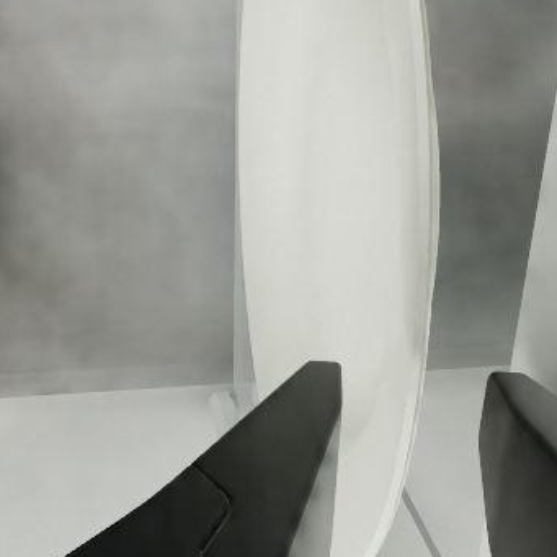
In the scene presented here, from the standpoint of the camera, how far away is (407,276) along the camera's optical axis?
12.3cm

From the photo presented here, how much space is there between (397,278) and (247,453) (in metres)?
0.064

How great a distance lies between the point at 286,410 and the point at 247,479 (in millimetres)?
17

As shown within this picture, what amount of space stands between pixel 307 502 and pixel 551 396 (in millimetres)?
38

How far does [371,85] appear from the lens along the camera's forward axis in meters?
0.171

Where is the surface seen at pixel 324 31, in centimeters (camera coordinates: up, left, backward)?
(5.5, -1.0, -20.4)

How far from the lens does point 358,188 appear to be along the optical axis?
0.182 metres

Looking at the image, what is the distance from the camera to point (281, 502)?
6.8 cm

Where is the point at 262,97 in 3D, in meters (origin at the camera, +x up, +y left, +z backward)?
(0.047, 0.004, -0.241)

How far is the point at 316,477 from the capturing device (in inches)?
2.93

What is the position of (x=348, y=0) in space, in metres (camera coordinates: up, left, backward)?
(0.055, -0.014, -0.184)

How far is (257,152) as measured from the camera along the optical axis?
249mm

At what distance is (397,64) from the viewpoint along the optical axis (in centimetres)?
12.9

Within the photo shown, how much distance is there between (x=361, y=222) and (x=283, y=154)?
0.063m

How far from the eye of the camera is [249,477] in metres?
0.072

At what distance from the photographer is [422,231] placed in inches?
4.47
